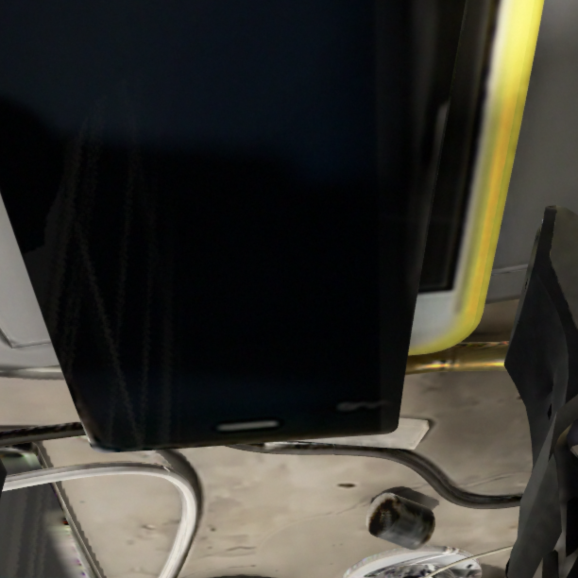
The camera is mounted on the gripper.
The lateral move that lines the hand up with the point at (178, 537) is 0.7 in left.
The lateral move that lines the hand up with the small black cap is 1.8 in right.
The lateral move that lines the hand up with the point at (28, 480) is 2.0 in left.
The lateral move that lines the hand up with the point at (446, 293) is 1.6 in right.
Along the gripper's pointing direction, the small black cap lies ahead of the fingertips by 0.7 in.
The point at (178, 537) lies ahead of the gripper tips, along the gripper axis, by 1.0 in.
